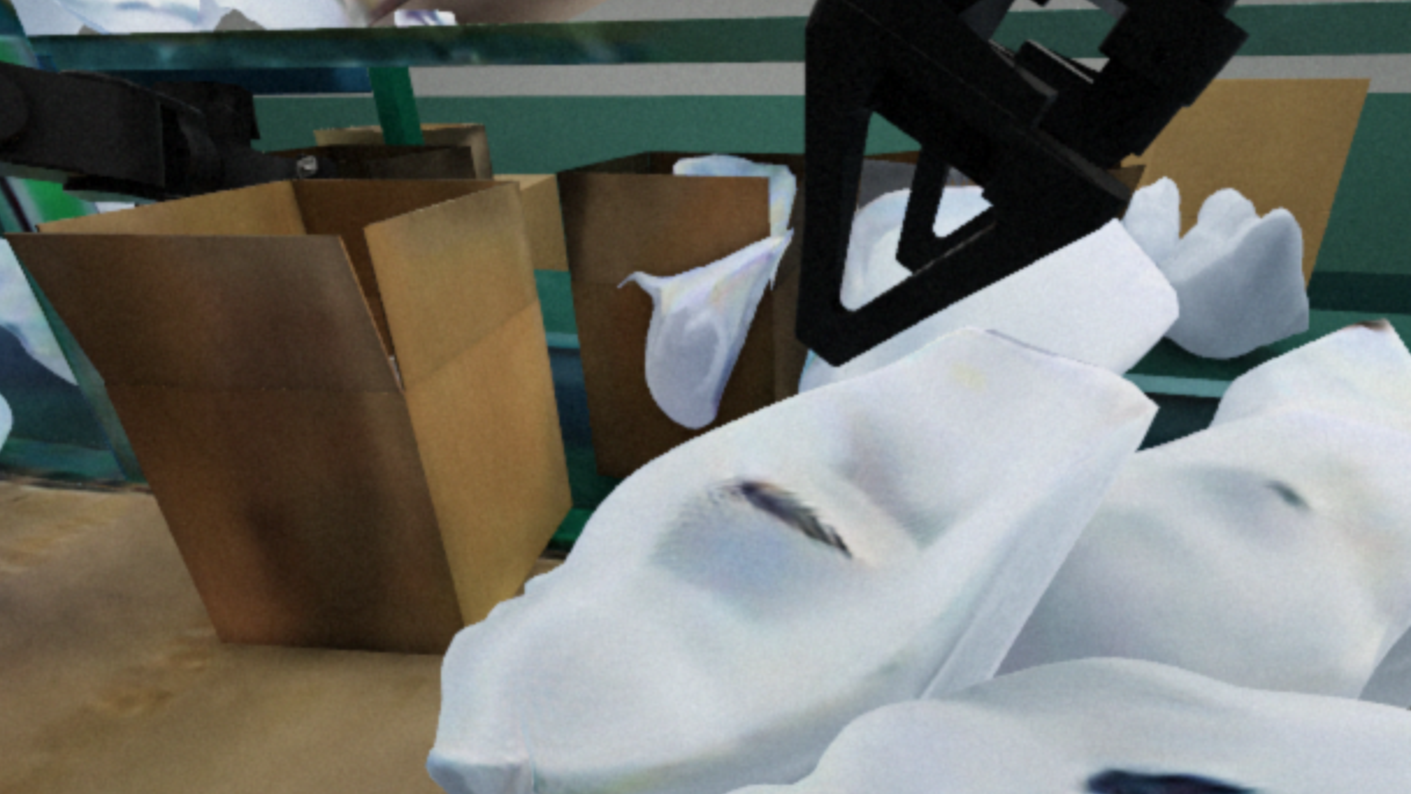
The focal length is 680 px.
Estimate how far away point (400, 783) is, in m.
0.37
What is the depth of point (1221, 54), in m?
0.11
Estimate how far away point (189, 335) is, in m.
0.36
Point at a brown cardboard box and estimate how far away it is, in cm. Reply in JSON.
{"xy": [469, 465], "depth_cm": 43.7}
